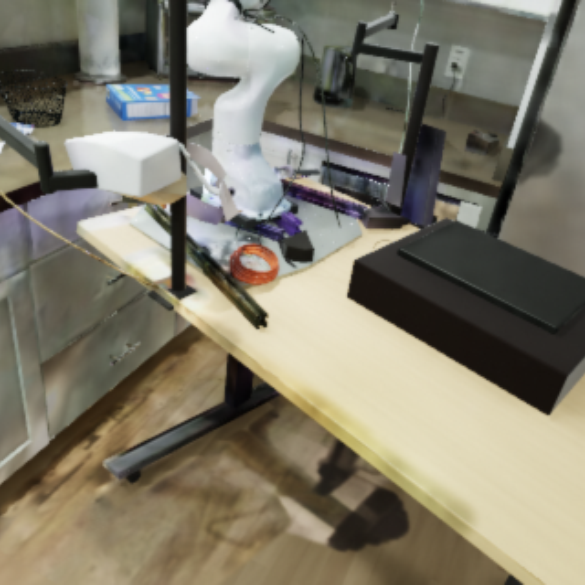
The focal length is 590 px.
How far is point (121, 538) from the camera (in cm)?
161.9
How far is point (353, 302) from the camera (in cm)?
120.1
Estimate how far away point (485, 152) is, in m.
1.999
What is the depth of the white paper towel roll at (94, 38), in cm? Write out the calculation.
Actual span ≈ 12.8 cm
Edge pixels: (78, 39), (118, 38)
Span in the image = √((118 − 78)² + (39 − 38)²) = 40 px
Distance = focal length × actual span ÷ span in the image = 590 × 12.8 ÷ 40 = 188.8 cm
